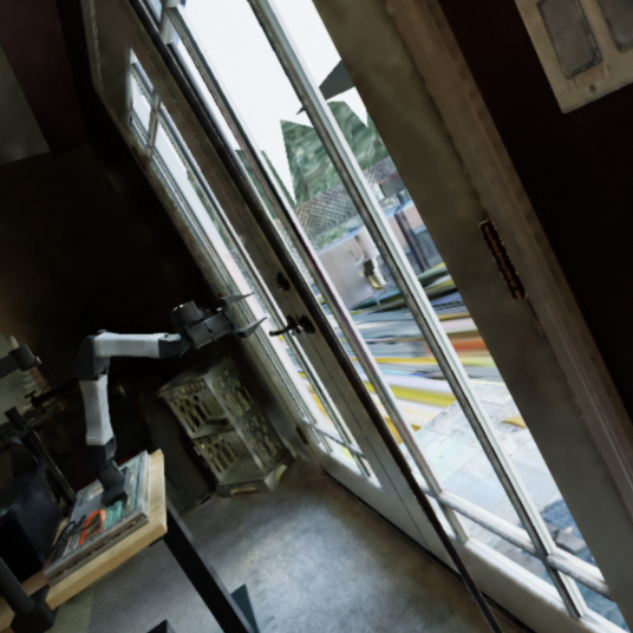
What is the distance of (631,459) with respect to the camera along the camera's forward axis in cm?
59.7

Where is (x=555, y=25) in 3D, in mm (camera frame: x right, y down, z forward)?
(193, -235, 403)

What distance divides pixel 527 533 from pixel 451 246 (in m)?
0.629

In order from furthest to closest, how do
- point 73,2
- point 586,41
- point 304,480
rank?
point 304,480, point 73,2, point 586,41

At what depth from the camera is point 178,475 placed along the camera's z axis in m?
2.816

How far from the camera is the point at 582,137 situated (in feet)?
1.471

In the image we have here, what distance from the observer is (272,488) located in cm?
264.8

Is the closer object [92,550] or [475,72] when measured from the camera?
[475,72]

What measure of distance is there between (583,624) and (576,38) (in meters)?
1.059

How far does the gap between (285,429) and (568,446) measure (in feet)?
7.450

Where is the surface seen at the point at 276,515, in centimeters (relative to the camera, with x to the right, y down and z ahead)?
(-19.2, 95.6, 239.5)

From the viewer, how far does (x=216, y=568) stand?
223.8 centimetres

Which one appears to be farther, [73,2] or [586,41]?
[73,2]

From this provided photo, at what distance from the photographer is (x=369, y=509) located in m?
2.056

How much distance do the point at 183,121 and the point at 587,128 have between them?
118.6 cm

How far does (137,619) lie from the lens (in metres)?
2.187

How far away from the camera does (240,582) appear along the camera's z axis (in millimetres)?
2054

